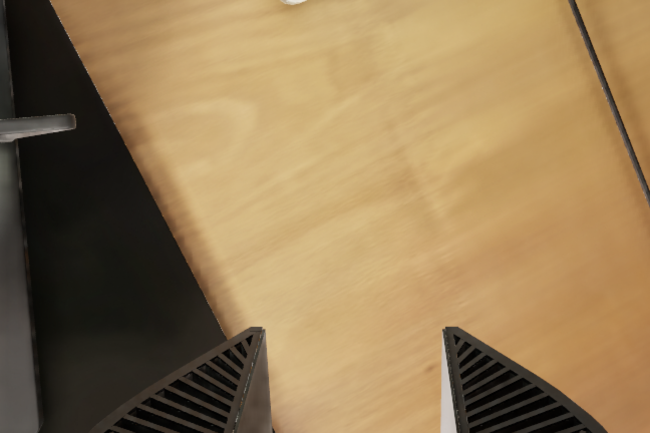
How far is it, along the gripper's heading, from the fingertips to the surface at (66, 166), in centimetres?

approx. 17.7 centimetres

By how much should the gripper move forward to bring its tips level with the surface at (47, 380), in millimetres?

approx. 150 millimetres

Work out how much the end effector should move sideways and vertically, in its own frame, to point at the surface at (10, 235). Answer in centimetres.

left 14.2 centimetres and down 2.9 centimetres

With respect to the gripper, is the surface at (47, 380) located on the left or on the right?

left

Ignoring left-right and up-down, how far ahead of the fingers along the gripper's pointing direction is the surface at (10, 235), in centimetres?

approx. 15.7 centimetres

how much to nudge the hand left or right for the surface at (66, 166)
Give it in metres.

left 0.124 metres

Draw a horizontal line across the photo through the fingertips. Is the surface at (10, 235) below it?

no

